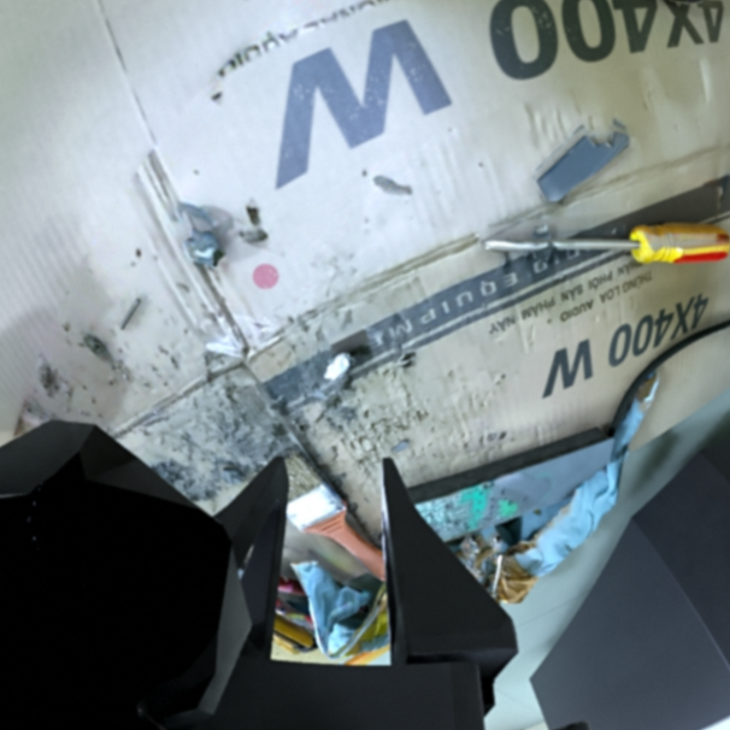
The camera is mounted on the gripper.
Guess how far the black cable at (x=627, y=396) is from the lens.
25.4 cm, roughly.

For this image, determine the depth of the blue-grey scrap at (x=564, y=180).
It's roughly 17.8 cm from the lens.

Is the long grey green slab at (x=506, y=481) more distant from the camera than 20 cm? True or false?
true

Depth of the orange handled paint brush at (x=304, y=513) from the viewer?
It's roughly 25.6 cm from the lens.

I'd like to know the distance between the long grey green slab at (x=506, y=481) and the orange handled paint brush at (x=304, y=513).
Best guess: 13.7 cm.

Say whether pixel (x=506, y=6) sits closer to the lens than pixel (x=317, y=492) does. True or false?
true

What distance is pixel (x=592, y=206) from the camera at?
Depth: 19.0 cm.

